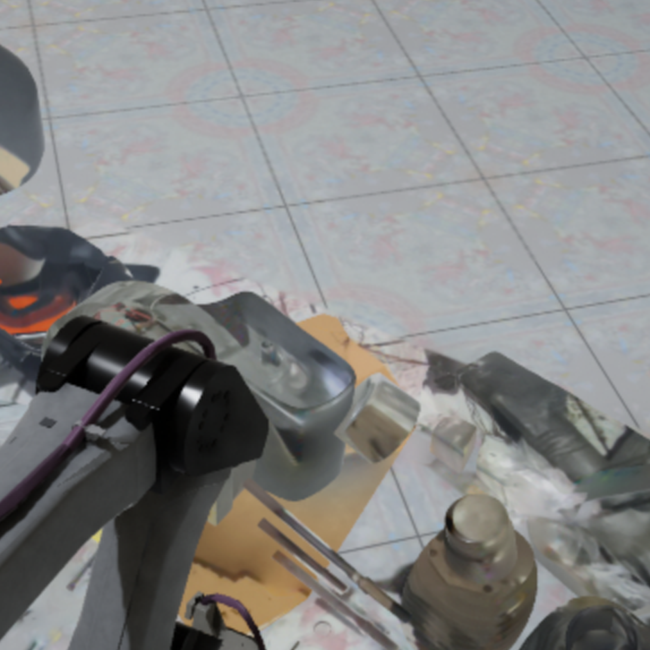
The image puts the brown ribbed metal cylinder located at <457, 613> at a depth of 98.2 centimeters.
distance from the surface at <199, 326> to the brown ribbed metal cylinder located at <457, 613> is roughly 34.9 centimeters
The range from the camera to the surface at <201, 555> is 109.5 centimeters.
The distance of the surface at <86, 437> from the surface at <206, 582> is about 58.0 centimeters.
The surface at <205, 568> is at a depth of 108.4 centimeters.
